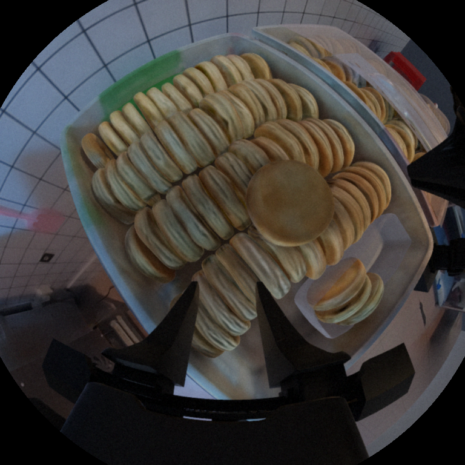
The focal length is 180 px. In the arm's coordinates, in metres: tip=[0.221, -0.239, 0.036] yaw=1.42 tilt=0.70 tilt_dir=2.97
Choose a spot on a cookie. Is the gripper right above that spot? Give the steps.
Cookie: pixel (102, 194)
Where the gripper would land: (228, 273)
Offset right in the image ≈ -0.170 m
Offset up in the image ≈ 0.098 m
Image right, in the arm's axes = (cos(yaw), sin(yaw)) = (cos(1.42), sin(1.42)) = (0.150, 0.989)
Image up, in the arm's axes = (-sin(yaw), cos(yaw)) = (-0.989, 0.150)
Move = offset right · image right + offset up · image up = -0.170 · (0.150, 0.989) + 0.098 · (-0.989, 0.150) = (-0.122, -0.153) m
Goal = tip + move = (0.221, -0.239) + (-0.122, -0.153) = (0.099, -0.392) m
Distance to move = √((-0.122)² + (-0.153)²) = 0.196 m
Lined up (within 0.02 m)? 0.196 ≥ 0.02, so no
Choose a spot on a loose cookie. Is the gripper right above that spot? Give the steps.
Loose cookie: pixel (298, 189)
Where the gripper would land: (228, 273)
Offset right in the image ≈ 0.074 m
Offset up in the image ≈ 0.088 m
Image right, in the arm's axes = (cos(yaw), sin(yaw)) = (cos(1.42), sin(1.42)) = (0.150, 0.989)
Image up, in the arm's axes = (-sin(yaw), cos(yaw)) = (-0.989, 0.150)
Move = offset right · image right + offset up · image up = 0.074 · (0.150, 0.989) + 0.088 · (-0.989, 0.150) = (-0.076, 0.086) m
Goal = tip + move = (0.221, -0.239) + (-0.076, 0.086) = (0.145, -0.153) m
Distance to move = √((-0.076)² + 0.086²) = 0.115 m
Lined up (within 0.02 m)? 0.115 ≥ 0.02, so no
